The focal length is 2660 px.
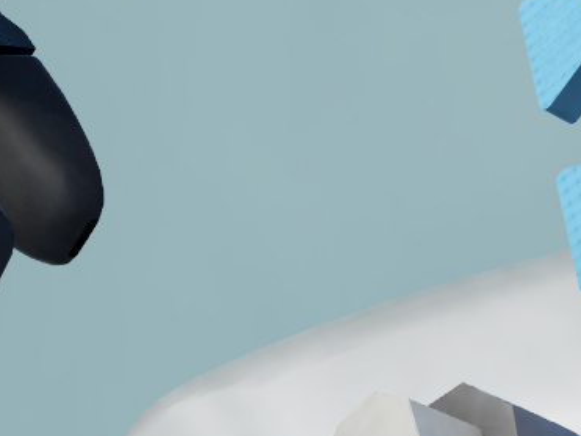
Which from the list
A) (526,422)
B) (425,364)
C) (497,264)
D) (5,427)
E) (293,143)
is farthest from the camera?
(5,427)

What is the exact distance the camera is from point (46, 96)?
16.61 inches

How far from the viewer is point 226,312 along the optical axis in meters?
1.37

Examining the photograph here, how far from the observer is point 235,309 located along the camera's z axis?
53.75 inches

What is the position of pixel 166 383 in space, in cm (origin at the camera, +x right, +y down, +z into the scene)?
(-6.4, 8.6, 139.1)

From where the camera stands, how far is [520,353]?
71.3cm

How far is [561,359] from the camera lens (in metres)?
0.71

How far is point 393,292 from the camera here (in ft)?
4.17

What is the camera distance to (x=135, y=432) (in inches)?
29.85

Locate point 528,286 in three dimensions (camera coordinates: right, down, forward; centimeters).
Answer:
(6.5, 1.9, 72.8)

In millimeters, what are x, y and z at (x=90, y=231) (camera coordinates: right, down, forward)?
(-31, 2, 418)

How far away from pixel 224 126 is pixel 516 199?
0.25 meters

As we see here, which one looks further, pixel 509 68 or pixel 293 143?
pixel 293 143

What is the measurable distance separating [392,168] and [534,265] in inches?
22.45

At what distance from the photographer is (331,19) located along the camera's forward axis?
4.550 feet

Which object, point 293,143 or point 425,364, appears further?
point 293,143

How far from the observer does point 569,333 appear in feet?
2.34

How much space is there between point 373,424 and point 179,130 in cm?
102.5

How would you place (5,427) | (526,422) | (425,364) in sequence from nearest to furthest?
1. (526,422)
2. (425,364)
3. (5,427)

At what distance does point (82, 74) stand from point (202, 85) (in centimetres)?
12.9

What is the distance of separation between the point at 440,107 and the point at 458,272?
0.310 feet

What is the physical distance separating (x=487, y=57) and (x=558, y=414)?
0.59 m
